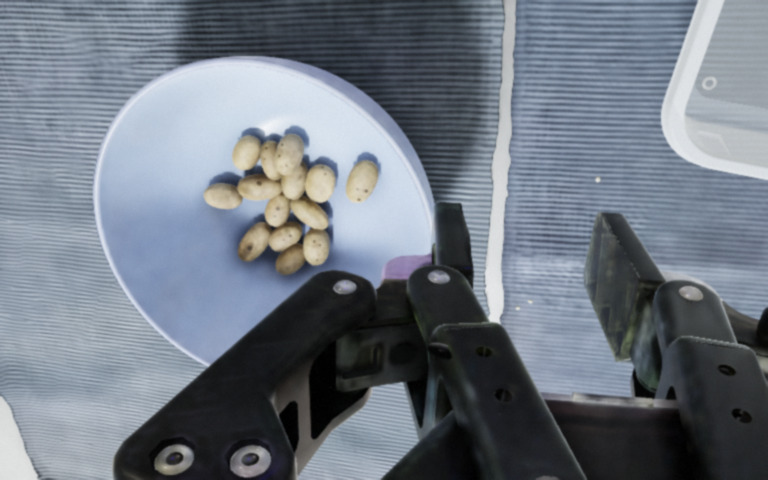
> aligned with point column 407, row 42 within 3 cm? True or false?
false
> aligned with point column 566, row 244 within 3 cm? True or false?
false
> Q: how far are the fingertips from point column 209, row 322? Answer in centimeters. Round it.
19 cm
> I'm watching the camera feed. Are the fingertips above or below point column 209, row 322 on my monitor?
above
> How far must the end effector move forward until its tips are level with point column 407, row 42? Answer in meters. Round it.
0.14 m
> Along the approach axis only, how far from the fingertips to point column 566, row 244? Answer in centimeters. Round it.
13 cm
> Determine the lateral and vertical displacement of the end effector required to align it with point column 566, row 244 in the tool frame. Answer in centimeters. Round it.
5 cm to the right; 7 cm down
